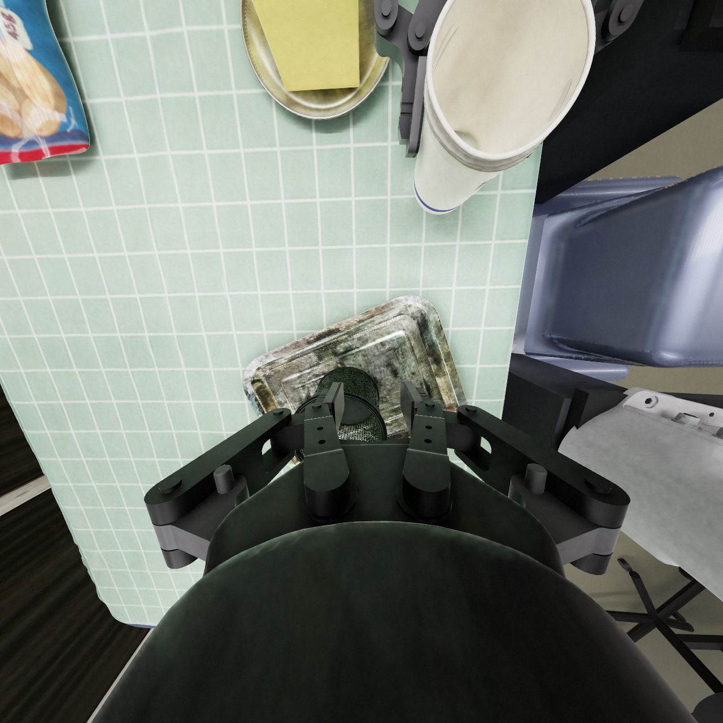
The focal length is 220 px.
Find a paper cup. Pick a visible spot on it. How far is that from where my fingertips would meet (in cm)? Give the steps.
Where the fingertips would meet: pixel (372, 399), depth ≈ 15.3 cm
Paper cup: pixel (507, 42), depth ≈ 11.6 cm
Ahead = object depth - fingertip depth = 11.6 - 15.3 = -3.7 cm
Right of the fingertips ≈ 7.1 cm
Down from the fingertips ≈ -19.6 cm
Distance = sqrt(ahead^2 + right^2 + down^2) = sqrt((-3.7)^2 + 7.1^2 + (-19.6)^2) = 21.2 cm
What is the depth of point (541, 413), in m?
0.32
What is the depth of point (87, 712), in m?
0.50
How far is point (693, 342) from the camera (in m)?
0.23
